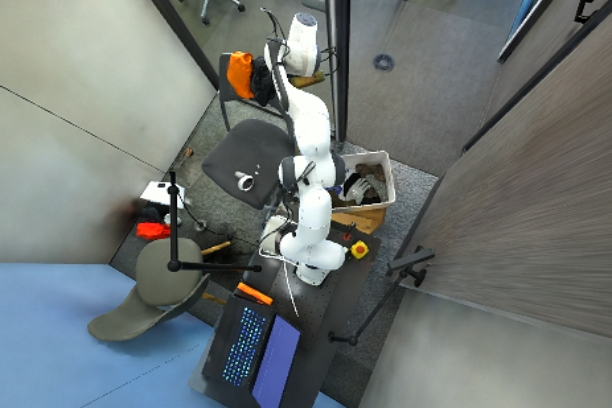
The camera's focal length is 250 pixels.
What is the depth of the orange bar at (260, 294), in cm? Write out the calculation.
Real size ~ 19.4 cm
Edge pixels: (239, 283), (273, 301)
Size in the image = sqrt((273 - 239)**2 + (301 - 283)**2) = 38 px
Distance from the camera = focal length * real size / size in the image = 250 * 19.4 / 38 = 127.6 cm
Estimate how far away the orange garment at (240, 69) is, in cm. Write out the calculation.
Real size ~ 20.6 cm
Edge pixels: (240, 52), (240, 96)
Size in the image = 96 - 52 = 44 px
Distance from the camera = focal length * real size / size in the image = 250 * 20.6 / 44 = 117.0 cm
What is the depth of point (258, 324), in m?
1.167
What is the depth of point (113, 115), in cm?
175.0
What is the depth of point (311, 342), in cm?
124.1
